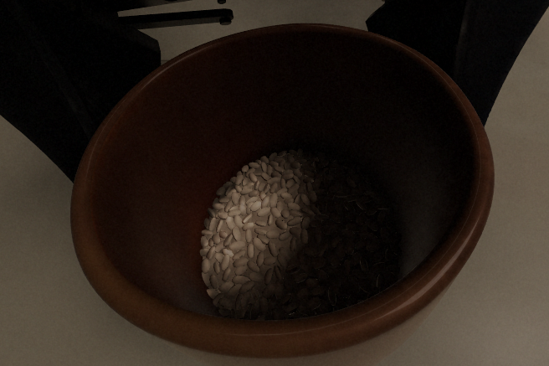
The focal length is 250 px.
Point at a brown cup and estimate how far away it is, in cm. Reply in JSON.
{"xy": [270, 198], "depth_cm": 8.3}
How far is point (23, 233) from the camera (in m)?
0.135
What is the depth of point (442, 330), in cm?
8.6
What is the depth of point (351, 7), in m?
0.275
